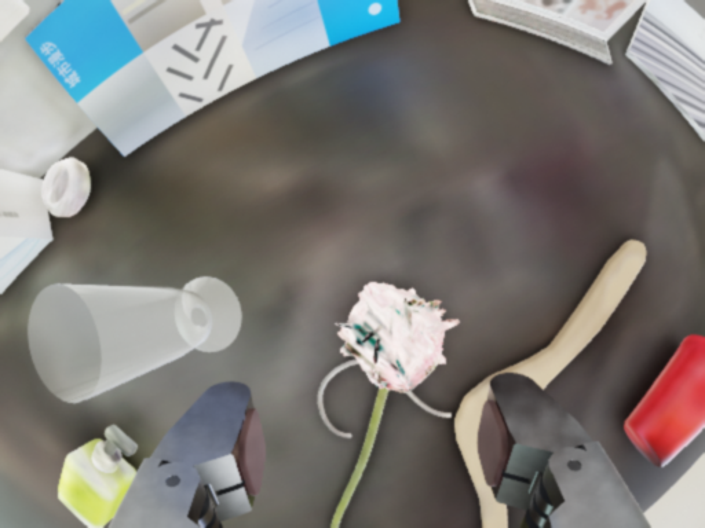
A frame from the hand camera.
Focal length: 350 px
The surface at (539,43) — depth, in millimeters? It's about 243 millimeters away.
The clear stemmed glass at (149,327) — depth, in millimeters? It's about 127 millimeters away.
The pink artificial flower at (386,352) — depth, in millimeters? It's about 180 millimeters away.
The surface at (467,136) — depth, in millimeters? It's about 239 millimeters away.
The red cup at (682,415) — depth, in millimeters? It's about 167 millimeters away.
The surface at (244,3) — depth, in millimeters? It's about 184 millimeters away.
